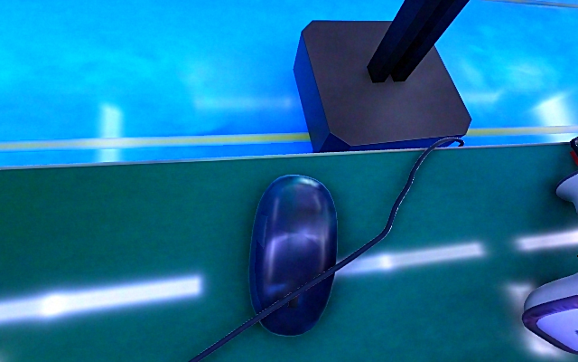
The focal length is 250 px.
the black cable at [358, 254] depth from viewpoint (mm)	177
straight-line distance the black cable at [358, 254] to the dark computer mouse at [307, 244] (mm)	37
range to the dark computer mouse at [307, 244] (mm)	171
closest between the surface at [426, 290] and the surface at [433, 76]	surface at [426, 290]
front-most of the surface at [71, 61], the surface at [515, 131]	surface at [71, 61]
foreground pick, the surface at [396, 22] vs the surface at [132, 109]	surface at [396, 22]
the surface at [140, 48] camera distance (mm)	1174
